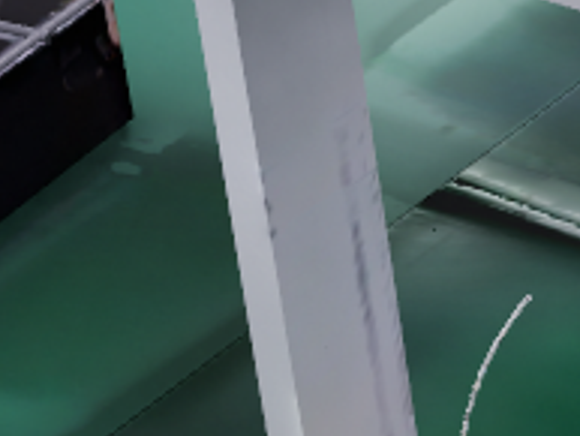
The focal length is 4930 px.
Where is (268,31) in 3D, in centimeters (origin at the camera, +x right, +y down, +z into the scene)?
(-0.8, -6.9, 181.8)

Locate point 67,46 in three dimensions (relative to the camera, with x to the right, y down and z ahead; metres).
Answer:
(-0.129, -0.099, 2.875)

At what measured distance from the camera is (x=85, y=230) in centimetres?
283.6

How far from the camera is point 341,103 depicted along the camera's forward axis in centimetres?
185.9

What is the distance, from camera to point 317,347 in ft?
6.19

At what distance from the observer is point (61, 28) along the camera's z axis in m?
2.87

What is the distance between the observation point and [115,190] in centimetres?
287.1

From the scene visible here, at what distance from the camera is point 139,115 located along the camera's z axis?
2945mm

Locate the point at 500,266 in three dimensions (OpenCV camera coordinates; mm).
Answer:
(117, 27, 2740)

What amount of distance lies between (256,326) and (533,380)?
768 mm

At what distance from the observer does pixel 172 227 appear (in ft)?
9.27

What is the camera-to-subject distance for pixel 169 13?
305.2cm

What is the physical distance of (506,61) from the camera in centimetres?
294.0
